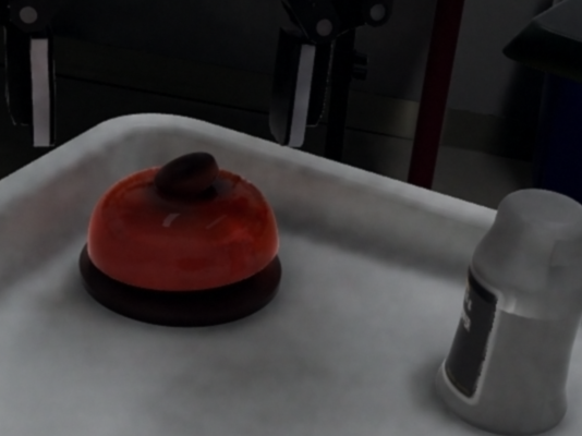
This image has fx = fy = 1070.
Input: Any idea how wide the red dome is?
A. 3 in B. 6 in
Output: A. 3 in
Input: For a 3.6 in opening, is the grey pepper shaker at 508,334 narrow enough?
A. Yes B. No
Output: A. Yes
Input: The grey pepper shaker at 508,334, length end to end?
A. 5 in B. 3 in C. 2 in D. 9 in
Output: B. 3 in
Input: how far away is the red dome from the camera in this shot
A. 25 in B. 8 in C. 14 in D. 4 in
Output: C. 14 in
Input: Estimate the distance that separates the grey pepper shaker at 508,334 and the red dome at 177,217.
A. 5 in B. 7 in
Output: A. 5 in
